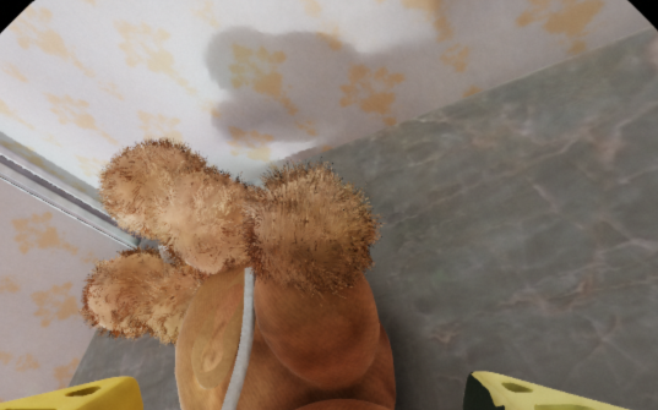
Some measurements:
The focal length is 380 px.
How much distance lies between point [199, 233] and the brown teddy bear at [255, 351], point to point? Round it. Use a full sentence. As the crow flies, point [199, 233] to the brown teddy bear at [255, 351] is 0.07m.
Tell me how far it is between point [527, 7] and point [511, 69]. Round it. Use a full sentence. A string stretched from point [527, 7] to point [511, 69] would measure 0.04m.
Could you check which is nearer to the camera, point [199, 233] or the brown teddy bear at [255, 351]? Use a full sentence. Point [199, 233] and the brown teddy bear at [255, 351] differ in depth, and the closer of them is the brown teddy bear at [255, 351].
Point [511, 69] — depth? Round it. Use a full sentence. In camera coordinates, point [511, 69] has a depth of 0.29m.
how far is it point [155, 143] to point [585, 5]
Round it. Use a full sentence. Measured point to point, point [155, 143] and point [585, 5] are 0.29m apart.
